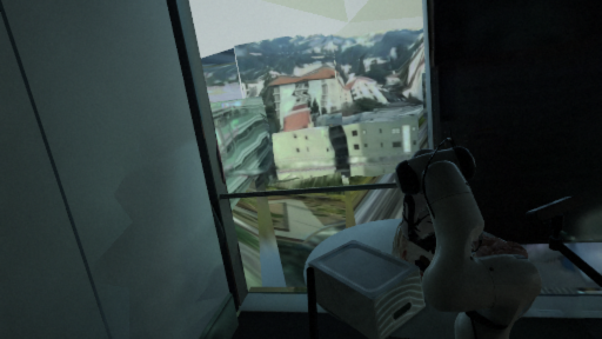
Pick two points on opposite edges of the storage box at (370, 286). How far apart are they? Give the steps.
True size ~ 40.5 cm
Opposite edges: (324, 254), (413, 316)
Apparent size = sqrt((413 - 324)**2 + (316 - 254)**2) = 108 px
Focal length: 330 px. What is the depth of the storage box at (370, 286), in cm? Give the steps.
Distance from the camera = focal length * true size / apparent size = 330 * 40.5 / 108 = 123.8 cm
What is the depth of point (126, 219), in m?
1.497
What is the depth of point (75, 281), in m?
1.231
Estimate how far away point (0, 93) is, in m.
1.034
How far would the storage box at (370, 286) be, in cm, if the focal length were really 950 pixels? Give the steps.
Distance from the camera = focal length * true size / apparent size = 950 * 40.5 / 108 = 356.2 cm
